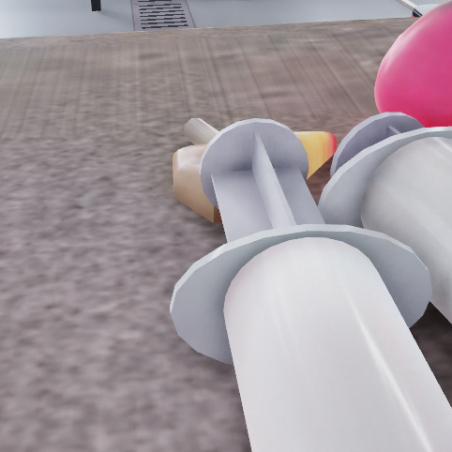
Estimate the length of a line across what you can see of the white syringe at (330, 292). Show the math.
Physical span ~ 5.2 cm
Opposite edges: (177, 331), (427, 268)
Span in the image = sqrt((427 - 177)**2 + (331 - 268)**2) = 258 px
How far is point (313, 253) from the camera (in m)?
0.13
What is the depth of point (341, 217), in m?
0.18
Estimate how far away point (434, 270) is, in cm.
15.3
